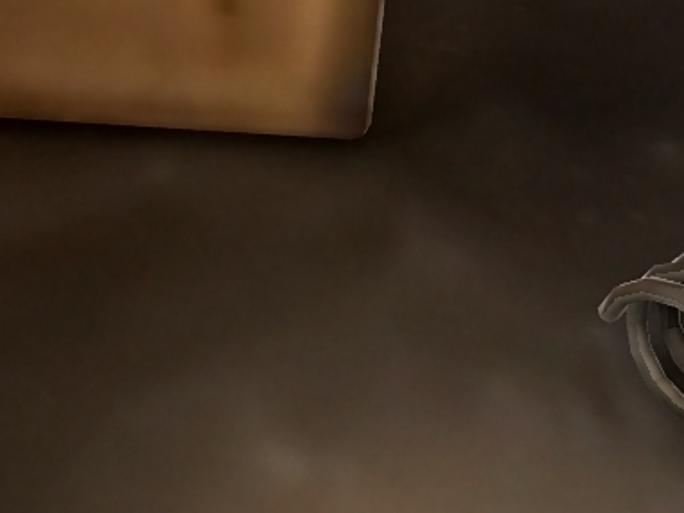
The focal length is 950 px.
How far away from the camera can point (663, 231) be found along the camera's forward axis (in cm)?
15.3

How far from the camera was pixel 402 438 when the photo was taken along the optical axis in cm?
11.9

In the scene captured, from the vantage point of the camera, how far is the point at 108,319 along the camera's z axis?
0.130 meters

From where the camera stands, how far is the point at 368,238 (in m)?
0.147

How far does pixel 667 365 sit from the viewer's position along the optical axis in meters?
0.132

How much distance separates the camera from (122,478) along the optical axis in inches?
4.41

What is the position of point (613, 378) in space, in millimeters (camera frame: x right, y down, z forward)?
(36, 16, 130)

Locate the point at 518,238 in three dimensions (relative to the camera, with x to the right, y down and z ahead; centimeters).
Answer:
(2.7, -0.3, 14.9)

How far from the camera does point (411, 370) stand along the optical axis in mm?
128

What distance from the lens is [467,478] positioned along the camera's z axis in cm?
11.6

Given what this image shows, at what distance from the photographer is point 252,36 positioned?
0.148 metres
